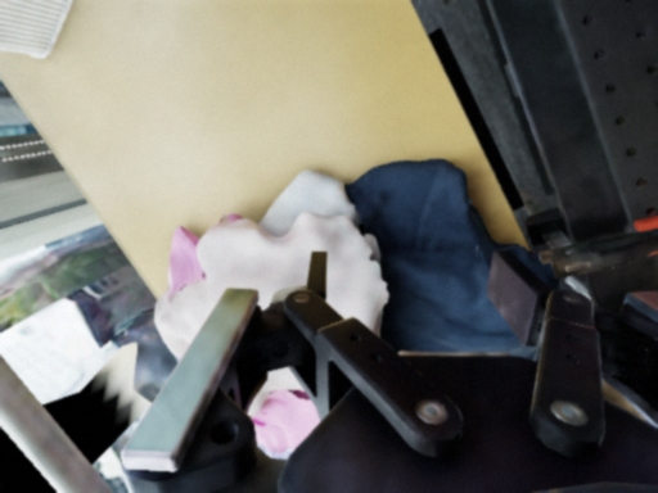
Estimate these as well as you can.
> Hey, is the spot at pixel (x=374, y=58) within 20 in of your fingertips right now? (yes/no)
yes
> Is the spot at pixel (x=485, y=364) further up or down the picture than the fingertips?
down
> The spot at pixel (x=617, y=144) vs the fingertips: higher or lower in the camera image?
higher
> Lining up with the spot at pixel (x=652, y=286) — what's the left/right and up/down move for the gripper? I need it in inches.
right 9.4 in, then down 3.3 in
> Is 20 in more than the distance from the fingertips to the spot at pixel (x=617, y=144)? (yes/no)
yes
